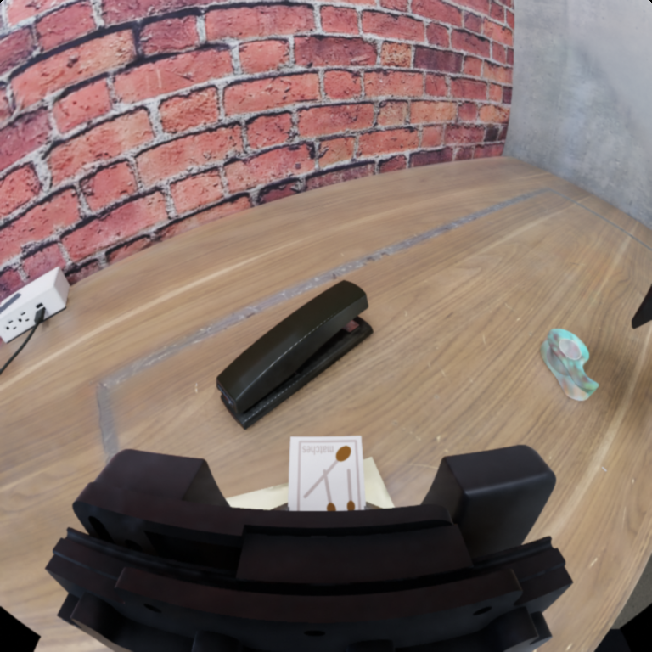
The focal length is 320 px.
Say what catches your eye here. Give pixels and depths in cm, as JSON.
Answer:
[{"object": "white power strip box", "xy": [37, 295], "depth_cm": 32.9}, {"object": "black stapler", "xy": [272, 379], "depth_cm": 23.9}, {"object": "green tape dispenser", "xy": [555, 348], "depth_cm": 25.9}]

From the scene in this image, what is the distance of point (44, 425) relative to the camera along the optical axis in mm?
233

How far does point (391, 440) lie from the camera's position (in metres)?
0.232

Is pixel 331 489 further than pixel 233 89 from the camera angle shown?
No

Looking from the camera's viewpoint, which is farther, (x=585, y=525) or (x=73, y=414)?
(x=73, y=414)

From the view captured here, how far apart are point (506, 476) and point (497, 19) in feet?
3.726

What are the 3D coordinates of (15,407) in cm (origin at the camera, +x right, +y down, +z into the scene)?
(-38.0, 10.0, 24.5)

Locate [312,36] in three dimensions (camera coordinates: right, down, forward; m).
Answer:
(-0.023, -0.500, 0.385)

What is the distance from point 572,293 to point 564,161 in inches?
29.72

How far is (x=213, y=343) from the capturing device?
0.312 meters

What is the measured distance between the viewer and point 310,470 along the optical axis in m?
0.136

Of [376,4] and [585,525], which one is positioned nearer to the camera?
[585,525]

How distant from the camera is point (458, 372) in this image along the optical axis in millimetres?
274

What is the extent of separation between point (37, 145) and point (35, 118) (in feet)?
0.140

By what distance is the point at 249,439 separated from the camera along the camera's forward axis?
23.7cm

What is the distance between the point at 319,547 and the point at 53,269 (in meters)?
0.578

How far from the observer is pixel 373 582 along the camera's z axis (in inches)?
1.10

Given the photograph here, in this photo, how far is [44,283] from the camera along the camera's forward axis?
0.349 m
